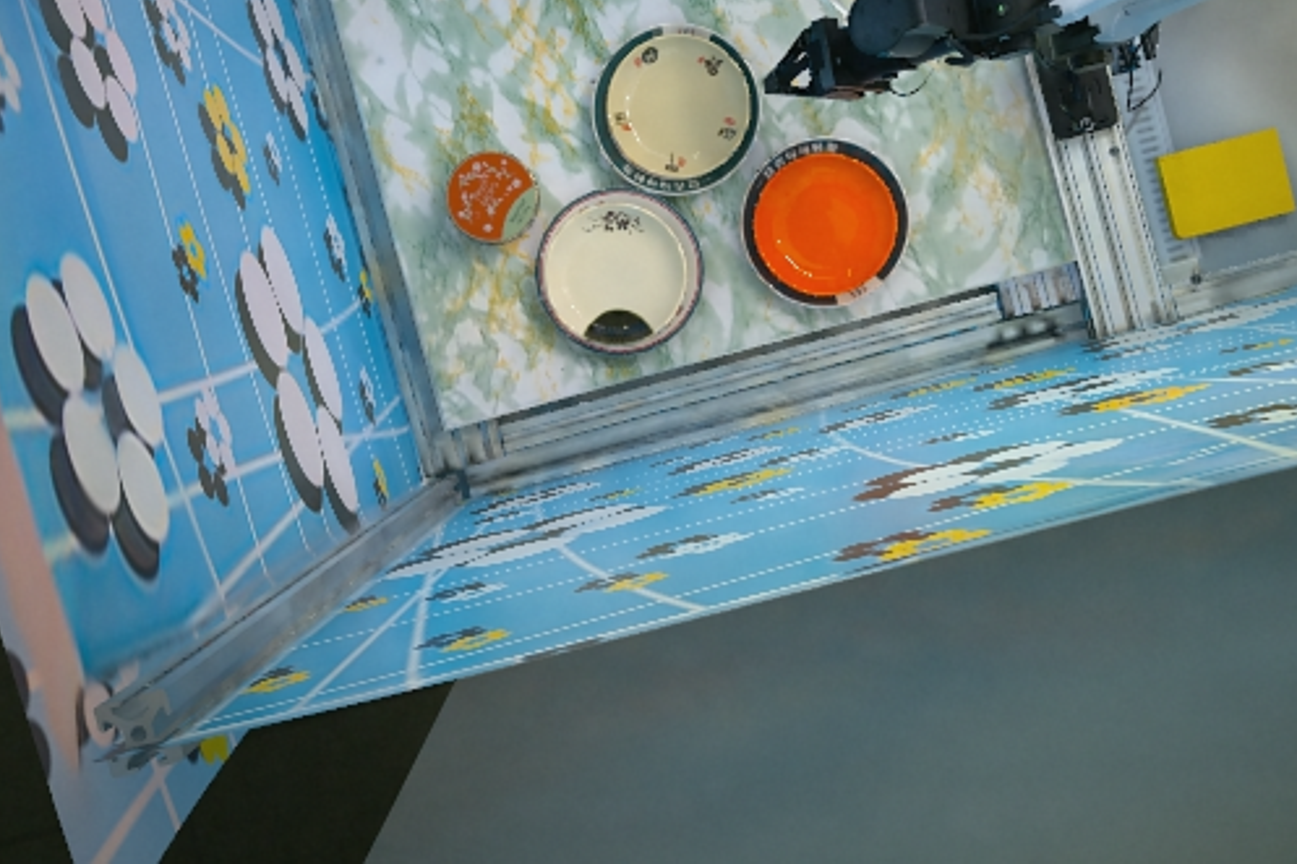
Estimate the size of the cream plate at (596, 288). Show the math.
True size ≈ 15.1 cm
Edges: (615, 204), (615, 346)
Size in pixels = 346 - 204 = 142 px
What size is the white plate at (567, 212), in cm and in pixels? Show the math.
True size ≈ 18.0 cm
Edges: (534, 272), (704, 272)
Size in pixels = 704 - 534 = 170 px
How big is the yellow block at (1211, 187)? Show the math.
True size ≈ 13.3 cm
Edges: (1163, 199), (1286, 169)
Size in pixels = √((1286 - 1163)² + (199 - 169)²) = 127 px
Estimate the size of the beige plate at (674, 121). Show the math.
True size ≈ 15.1 cm
Edges: (679, 33), (679, 177)
Size in pixels = 177 - 33 = 144 px
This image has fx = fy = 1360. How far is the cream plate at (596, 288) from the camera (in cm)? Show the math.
Distance = focal length · true size / size in pixels = 1360 · 15.1 / 142 = 144.6 cm
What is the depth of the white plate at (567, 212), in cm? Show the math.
Distance = focal length · true size / size in pixels = 1360 · 18.0 / 170 = 144.0 cm
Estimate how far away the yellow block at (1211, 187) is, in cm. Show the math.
Distance = focal length · true size / size in pixels = 1360 · 13.3 / 127 = 142.4 cm
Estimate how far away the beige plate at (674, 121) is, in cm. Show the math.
Distance = focal length · true size / size in pixels = 1360 · 15.1 / 144 = 142.6 cm
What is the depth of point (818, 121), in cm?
146.6
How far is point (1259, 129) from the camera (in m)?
1.465
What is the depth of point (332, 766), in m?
2.244
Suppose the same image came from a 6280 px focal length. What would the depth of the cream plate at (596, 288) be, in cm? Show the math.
Distance = focal length · true size / size in pixels = 6280 · 15.1 / 142 = 667.8 cm
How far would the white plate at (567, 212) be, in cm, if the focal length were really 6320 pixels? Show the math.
Distance = focal length · true size / size in pixels = 6320 · 18.0 / 170 = 669.2 cm
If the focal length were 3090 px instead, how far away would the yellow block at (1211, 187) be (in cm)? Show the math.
Distance = focal length · true size / size in pixels = 3090 · 13.3 / 127 = 323.6 cm
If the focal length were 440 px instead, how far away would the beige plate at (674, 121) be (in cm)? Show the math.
Distance = focal length · true size / size in pixels = 440 · 15.1 / 144 = 46.1 cm
